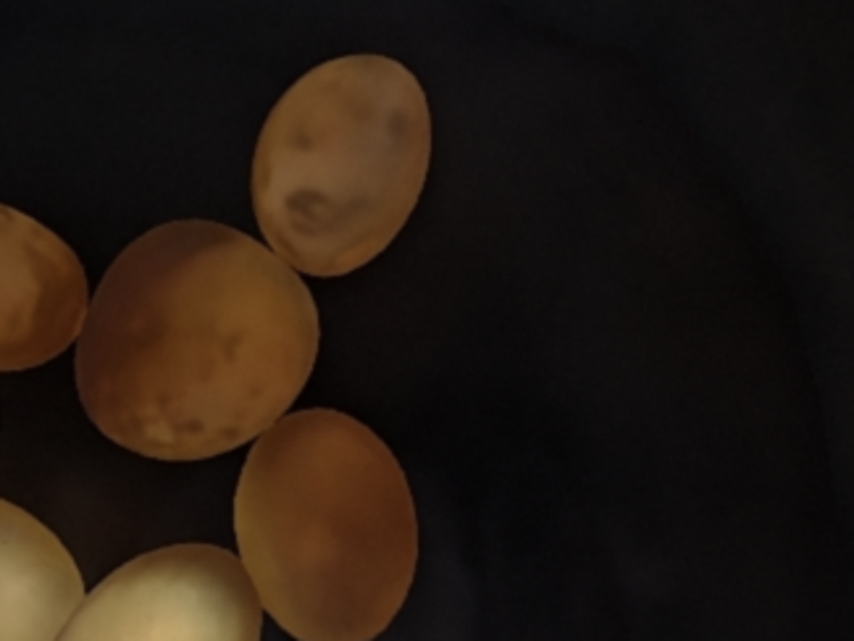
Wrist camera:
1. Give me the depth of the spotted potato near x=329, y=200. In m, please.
0.286
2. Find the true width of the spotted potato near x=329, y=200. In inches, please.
1.5
